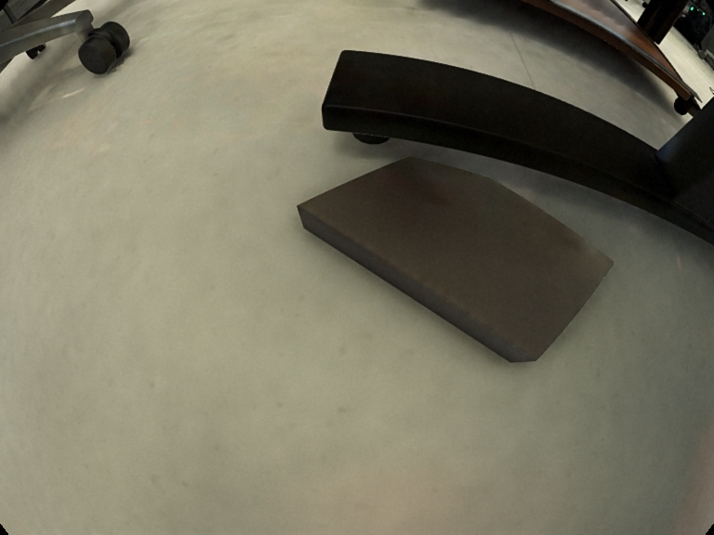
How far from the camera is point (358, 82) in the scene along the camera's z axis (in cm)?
15.6

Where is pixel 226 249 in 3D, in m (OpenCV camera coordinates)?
(-0.078, -0.011, 0.170)

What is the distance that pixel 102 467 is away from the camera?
12.0 centimetres

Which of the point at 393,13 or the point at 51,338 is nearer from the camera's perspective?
the point at 51,338

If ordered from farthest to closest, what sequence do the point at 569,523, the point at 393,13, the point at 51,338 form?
the point at 393,13 → the point at 51,338 → the point at 569,523

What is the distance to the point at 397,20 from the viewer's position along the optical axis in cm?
25.8

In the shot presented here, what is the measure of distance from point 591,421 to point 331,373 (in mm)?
174

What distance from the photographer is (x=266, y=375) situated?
0.486 feet

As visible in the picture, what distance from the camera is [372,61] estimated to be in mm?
164

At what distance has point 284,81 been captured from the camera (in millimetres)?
217

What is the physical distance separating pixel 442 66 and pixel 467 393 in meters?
0.204

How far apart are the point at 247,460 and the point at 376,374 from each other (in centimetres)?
8.6

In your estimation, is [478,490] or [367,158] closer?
[478,490]

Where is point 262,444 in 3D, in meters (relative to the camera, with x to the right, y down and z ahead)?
(-0.050, 0.094, 0.136)

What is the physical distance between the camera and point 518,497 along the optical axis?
0.125 m

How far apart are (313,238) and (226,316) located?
0.067 m

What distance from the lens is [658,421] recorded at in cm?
13.2
